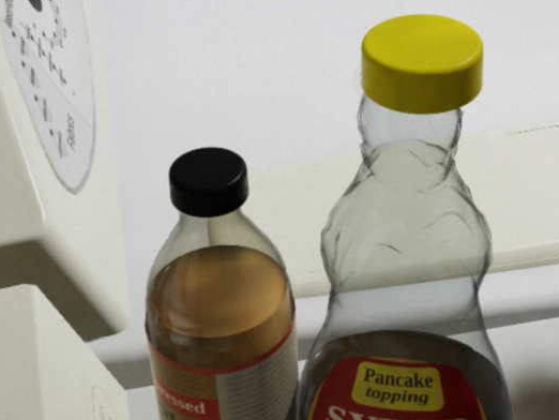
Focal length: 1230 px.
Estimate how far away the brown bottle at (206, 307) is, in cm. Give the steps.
Real size ≈ 6.2 cm
Endpoints: (145, 310), (294, 303)
Apparent size = √((294 − 145)² + (310 − 303)²) = 149 px
Distance from the camera = focal length × real size ÷ apparent size = 1230 × 6.2 ÷ 149 = 51.2 cm
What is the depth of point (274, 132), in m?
0.820
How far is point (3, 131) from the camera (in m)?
0.650
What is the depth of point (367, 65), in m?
0.436
